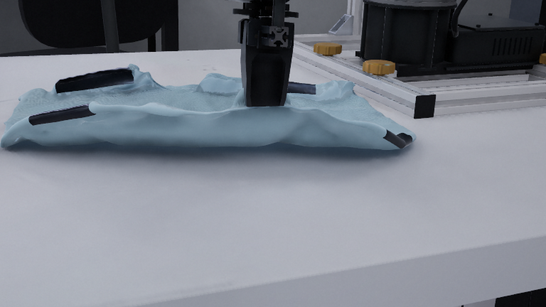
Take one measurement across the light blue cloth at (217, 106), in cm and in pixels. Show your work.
Physical size: about 29.7 cm
Endpoints: (17, 105), (373, 107)
Size in the image = sqrt((373 - 17)^2 + (107 - 105)^2) = 356 px
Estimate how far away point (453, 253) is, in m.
0.311
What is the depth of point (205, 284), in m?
0.272
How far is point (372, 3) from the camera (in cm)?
63.4
